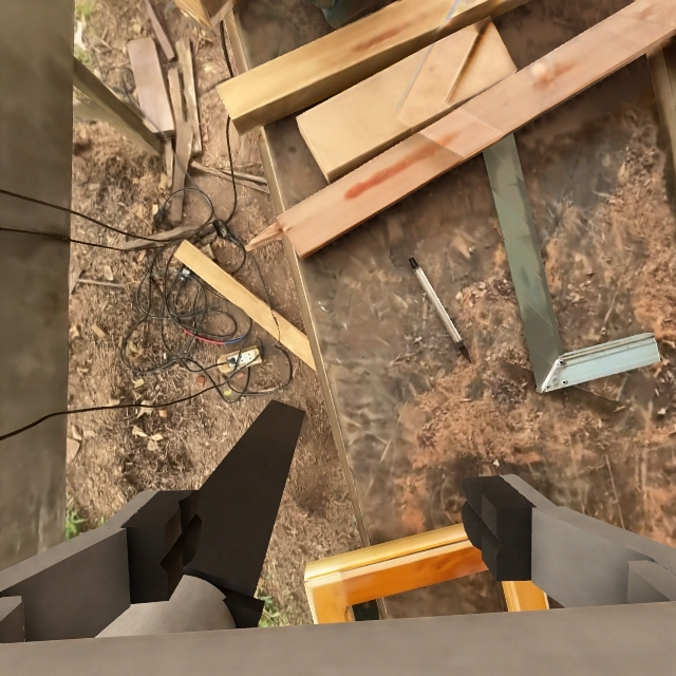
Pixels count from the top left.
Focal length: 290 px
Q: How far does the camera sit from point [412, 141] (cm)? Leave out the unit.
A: 30.9
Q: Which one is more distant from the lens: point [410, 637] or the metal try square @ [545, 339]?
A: metal try square @ [545, 339]
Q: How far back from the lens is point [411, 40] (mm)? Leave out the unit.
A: 303
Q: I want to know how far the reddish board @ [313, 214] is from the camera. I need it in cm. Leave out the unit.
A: 31.3
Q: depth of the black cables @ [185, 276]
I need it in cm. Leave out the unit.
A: 111.4
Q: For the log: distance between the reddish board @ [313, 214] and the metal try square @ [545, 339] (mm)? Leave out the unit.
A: 312
